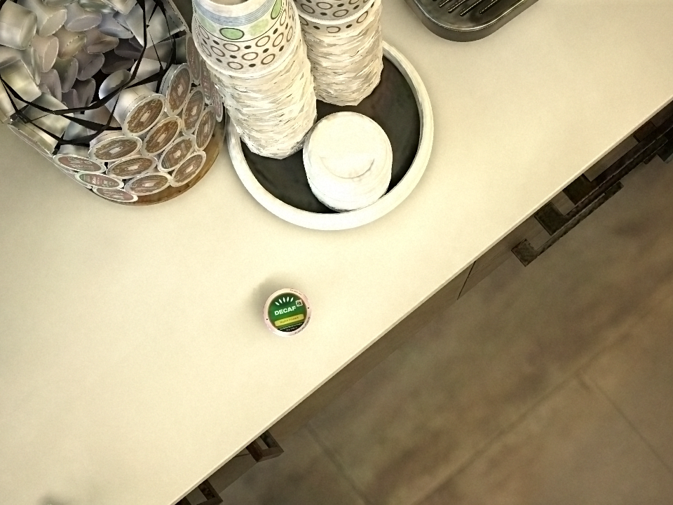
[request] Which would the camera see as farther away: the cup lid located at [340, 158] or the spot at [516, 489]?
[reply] My answer is the spot at [516, 489].
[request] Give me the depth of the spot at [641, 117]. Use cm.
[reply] The depth is 113.1 centimeters.
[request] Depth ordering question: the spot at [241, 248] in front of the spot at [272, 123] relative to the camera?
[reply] no
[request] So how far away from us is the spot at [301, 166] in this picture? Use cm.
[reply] Approximately 113.2 centimeters.
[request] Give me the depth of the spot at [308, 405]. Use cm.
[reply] Approximately 153.0 centimeters.
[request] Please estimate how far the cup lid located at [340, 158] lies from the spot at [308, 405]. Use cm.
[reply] Looks like 57.8 centimeters.
